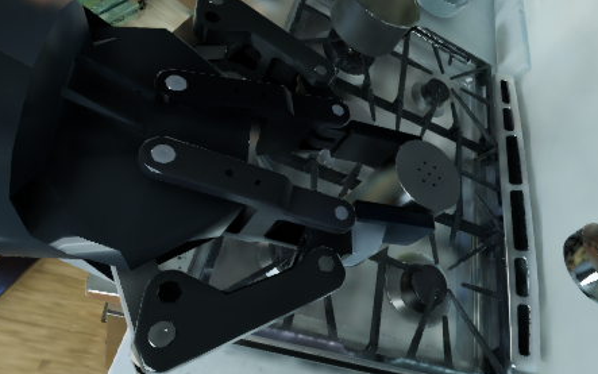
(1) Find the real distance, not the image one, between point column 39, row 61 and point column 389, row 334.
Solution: roughly 0.683 meters
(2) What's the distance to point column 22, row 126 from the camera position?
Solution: The depth is 0.105 meters.
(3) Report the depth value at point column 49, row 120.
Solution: That's 0.112 meters.
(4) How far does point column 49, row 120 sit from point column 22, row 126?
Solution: My estimate is 0.008 meters.
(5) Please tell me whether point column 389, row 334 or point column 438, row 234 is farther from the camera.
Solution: My answer is point column 438, row 234.
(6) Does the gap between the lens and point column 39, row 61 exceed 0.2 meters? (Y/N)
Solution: N
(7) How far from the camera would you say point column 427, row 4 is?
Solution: About 1.057 meters.
